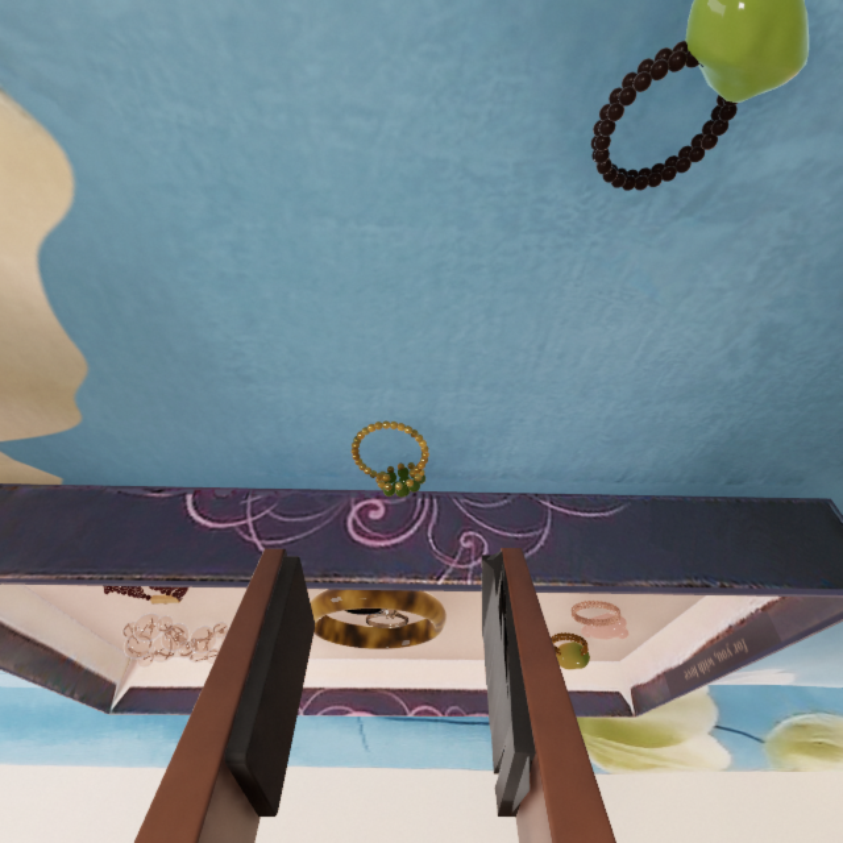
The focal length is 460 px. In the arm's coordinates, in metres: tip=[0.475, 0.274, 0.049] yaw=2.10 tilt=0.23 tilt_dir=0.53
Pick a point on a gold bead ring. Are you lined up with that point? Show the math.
Gold bead ring: at (386, 485)
Spot straight below the gripper: (400, 441)
Offset right in the image ≈ -0.004 m
Offset up in the image ≈ -0.008 m
Image right, in the arm's axes = (cos(yaw), sin(yaw)) = (cos(2.10), sin(2.10)) = (-0.505, 0.863)
Image up, in the arm's axes = (-sin(yaw), cos(yaw)) = (-0.863, -0.505)
Move = offset right × image right + offset up × image up = -0.004 × (-0.505, 0.863) + (-0.008) × (-0.863, -0.505) = (0.009, 0.001) m
New position = tip + move = (0.475, 0.274) + (0.009, 0.001) = (0.484, 0.275) m
Distance to move = √(0.009² + 0.001²) = 0.009 m
Lined up (within 0.02 m)? 0.009 < 0.02, so yes
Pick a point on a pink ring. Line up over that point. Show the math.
Pink ring: at (614, 622)
Spot straight below the gripper: (400, 441)
Offset right in the image ≈ 0.094 m
Offset up in the image ≈ -0.121 m
Image right, in the arm's axes = (cos(yaw), sin(yaw)) = (cos(2.10), sin(2.10)) = (-0.505, 0.863)
Image up, in the arm's axes = (-sin(yaw), cos(yaw)) = (-0.863, -0.505)
Move = offset right × image right + offset up × image up = 0.094 × (-0.505, 0.863) + (-0.121) × (-0.863, -0.505) = (0.057, 0.142) m
New position = tip + move = (0.475, 0.274) + (0.057, 0.142) = (0.532, 0.416) m
Distance to move = √(0.057² + 0.142²) = 0.153 m
Lined up already (within 0.02 m)? 0.153 ≥ 0.02, so no
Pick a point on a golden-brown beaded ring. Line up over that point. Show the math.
Golden-brown beaded ring: at (571, 656)
Spot straight below the gripper: (400, 441)
Offset right in the image ≈ 0.084 m
Offset up in the image ≈ -0.167 m
Image right, in the arm's axes = (cos(yaw), sin(yaw)) = (cos(2.10), sin(2.10)) = (-0.505, 0.863)
Image up, in the arm's axes = (-sin(yaw), cos(yaw)) = (-0.863, -0.505)
Move = offset right × image right + offset up × image up = 0.084 × (-0.505, 0.863) + (-0.167) × (-0.863, -0.505) = (0.102, 0.157) m
New position = tip + move = (0.475, 0.274) + (0.102, 0.157) = (0.577, 0.431) m
Distance to move = √(0.102² + 0.157²) = 0.187 m
Lined up already (within 0.02 m)? 0.187 ≥ 0.02, so no
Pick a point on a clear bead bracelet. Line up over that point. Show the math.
Clear bead bracelet: at (173, 635)
Spot straight below the gripper: (400, 441)
Offset right in the image ≈ -0.110 m
Offset up in the image ≈ -0.127 m
Image right, in the arm's axes = (cos(yaw), sin(yaw)) = (cos(2.10), sin(2.10)) = (-0.505, 0.863)
Image up, in the arm's axes = (-sin(yaw), cos(yaw)) = (-0.863, -0.505)
Move = offset right × image right + offset up × image up = -0.110 × (-0.505, 0.863) + (-0.127) × (-0.863, -0.505) = (0.165, -0.031) m
New position = tip + move = (0.475, 0.274) + (0.165, -0.031) = (0.640, 0.243) m
Distance to move = √(0.165² + (-0.031)²) = 0.168 m
Lined up already (within 0.02 m)? 0.168 ≥ 0.02, so no
